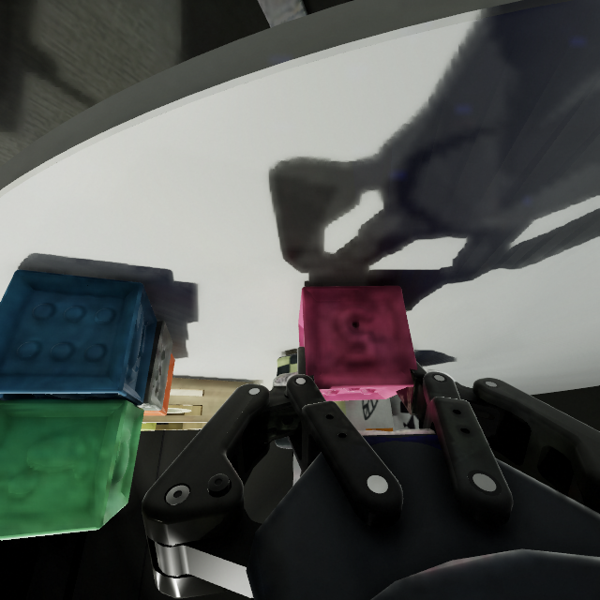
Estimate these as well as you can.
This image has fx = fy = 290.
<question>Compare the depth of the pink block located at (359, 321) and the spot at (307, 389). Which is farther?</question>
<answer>the pink block located at (359, 321)</answer>
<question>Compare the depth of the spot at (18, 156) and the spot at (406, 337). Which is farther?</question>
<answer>the spot at (406, 337)</answer>
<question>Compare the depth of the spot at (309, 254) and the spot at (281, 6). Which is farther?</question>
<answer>the spot at (281, 6)</answer>
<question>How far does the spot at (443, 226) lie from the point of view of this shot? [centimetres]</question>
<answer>11.5 centimeters</answer>
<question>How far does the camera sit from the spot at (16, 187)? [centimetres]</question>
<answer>9.1 centimeters</answer>
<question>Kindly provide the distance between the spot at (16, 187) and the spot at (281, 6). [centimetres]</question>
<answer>74.5 centimeters</answer>
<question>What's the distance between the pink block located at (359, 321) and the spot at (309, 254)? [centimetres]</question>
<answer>4.4 centimeters</answer>
